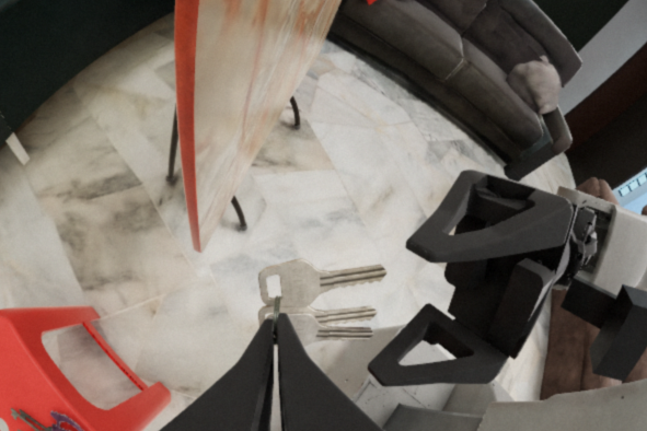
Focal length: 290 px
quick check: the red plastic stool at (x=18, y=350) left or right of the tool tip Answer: Left.
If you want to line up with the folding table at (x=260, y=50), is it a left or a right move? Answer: Left.
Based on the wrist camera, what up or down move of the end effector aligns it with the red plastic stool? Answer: Down by 193 millimeters.
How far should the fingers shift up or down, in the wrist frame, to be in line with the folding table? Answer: Up by 139 millimeters.
